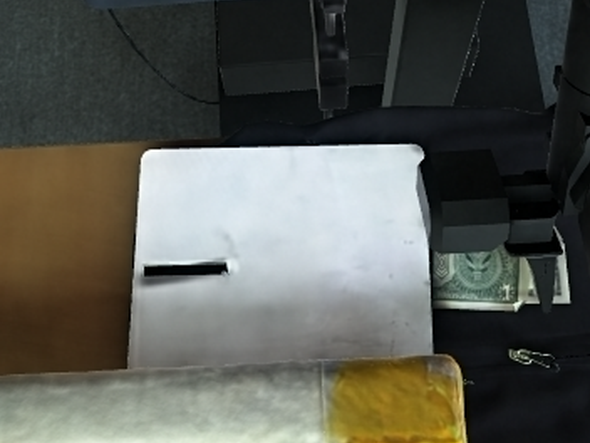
How far does point column 540, row 14 lie from the point of view of this shot?
Answer:
149.4 cm
For my depth test, please say which of point column 235, row 81 and the long roll at column 52, row 430 is the farther object.
Answer:
point column 235, row 81
What depth does the camera see point column 361, row 39 at?
Answer:
126.7 cm
What depth does the camera see point column 54, row 368 at?
Answer:
62.1 cm
What's the z-distance of point column 388, row 287 from the camera?
Answer:
60.7 cm
Roughly how far is the long roll at column 52, row 430 from point column 235, row 81 in the actual scene?
Answer:
83.8 cm
I'd like to know which is nearer the camera: point column 165, row 334 or point column 562, row 32.
Answer:
point column 165, row 334
Compute the norm of the vector from point column 562, row 32 to point column 540, row 14.
Answer:
4.7 cm
